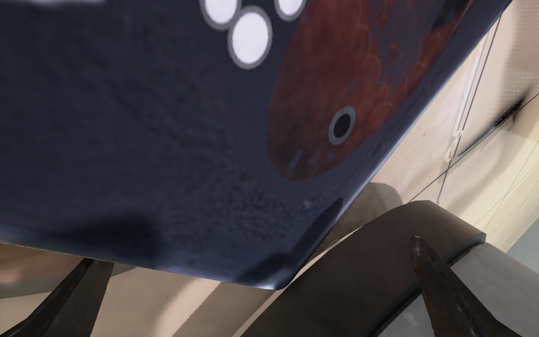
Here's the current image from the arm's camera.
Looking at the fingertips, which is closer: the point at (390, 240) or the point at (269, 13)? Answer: It would be the point at (269, 13).
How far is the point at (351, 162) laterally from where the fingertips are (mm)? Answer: Close to 38 millimeters right.
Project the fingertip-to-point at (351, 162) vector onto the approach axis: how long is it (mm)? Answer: About 24 millimeters, forward only.
